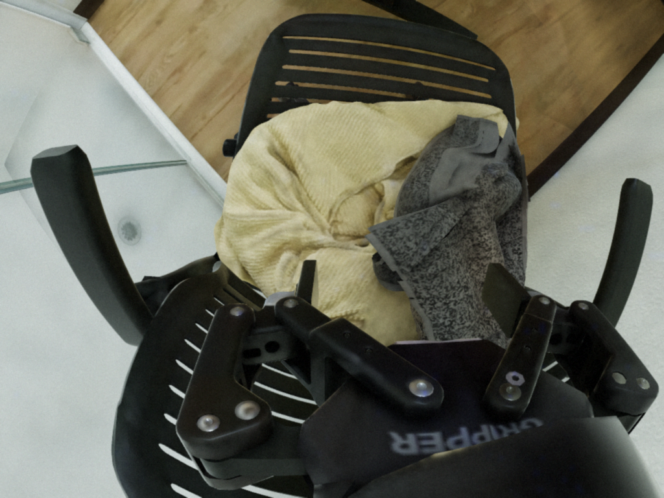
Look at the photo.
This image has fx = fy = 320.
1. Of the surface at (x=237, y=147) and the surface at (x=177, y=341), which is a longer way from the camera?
the surface at (x=237, y=147)
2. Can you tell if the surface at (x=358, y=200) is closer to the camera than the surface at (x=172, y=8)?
yes
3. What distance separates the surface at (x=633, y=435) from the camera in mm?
roughly 224 millimeters
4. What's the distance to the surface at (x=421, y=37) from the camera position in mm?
roughly 403 millimeters
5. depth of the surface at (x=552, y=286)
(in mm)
roughly 539 millimeters
